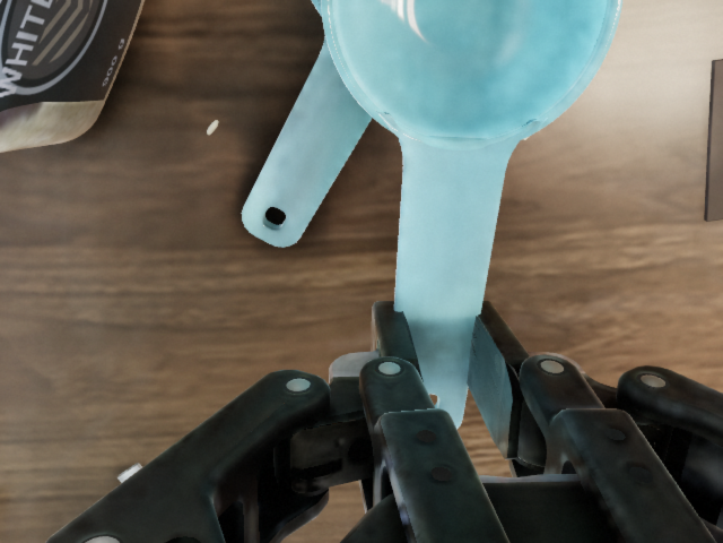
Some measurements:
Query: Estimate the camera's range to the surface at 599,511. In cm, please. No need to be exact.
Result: 9 cm
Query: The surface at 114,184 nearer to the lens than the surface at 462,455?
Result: no
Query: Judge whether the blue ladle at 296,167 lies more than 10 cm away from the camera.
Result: yes
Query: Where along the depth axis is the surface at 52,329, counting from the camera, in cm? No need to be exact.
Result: 23 cm
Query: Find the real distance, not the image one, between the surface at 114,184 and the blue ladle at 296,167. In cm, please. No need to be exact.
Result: 7 cm
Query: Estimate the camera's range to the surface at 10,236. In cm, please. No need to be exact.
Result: 22 cm
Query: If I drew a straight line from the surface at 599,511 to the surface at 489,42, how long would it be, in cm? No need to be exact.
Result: 12 cm
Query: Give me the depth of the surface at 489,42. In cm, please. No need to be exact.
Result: 16 cm
